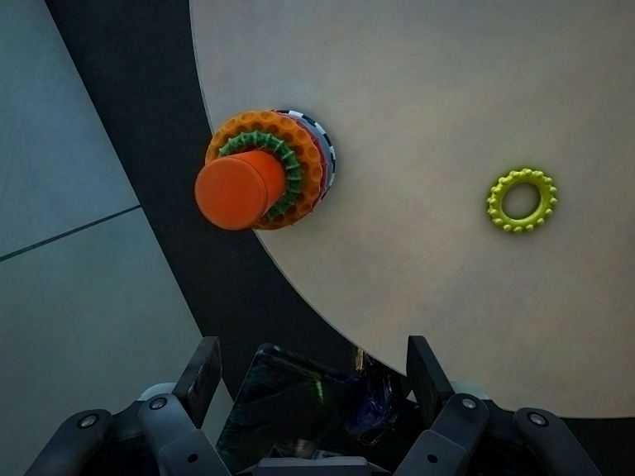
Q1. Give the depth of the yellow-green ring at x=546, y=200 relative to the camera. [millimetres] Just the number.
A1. 347

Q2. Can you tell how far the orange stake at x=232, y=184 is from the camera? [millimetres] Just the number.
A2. 176

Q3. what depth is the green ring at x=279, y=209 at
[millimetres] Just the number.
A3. 240

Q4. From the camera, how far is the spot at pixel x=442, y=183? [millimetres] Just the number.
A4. 358

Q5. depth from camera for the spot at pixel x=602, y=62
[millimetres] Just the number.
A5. 314

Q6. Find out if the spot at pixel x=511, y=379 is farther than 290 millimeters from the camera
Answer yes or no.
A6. Yes

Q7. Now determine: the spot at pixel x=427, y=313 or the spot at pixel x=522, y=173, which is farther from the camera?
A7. spot at pixel x=427, y=313

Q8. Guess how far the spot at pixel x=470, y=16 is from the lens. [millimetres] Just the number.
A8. 310

